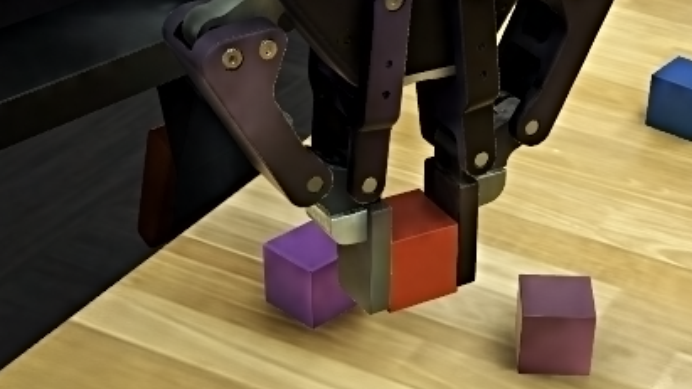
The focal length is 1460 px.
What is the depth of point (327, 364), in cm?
50.9
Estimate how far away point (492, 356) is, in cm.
52.0
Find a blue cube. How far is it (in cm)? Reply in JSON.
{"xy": [689, 93], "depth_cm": 64.2}
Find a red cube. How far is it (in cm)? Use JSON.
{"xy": [418, 246], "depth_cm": 44.7}
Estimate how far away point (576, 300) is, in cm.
50.5
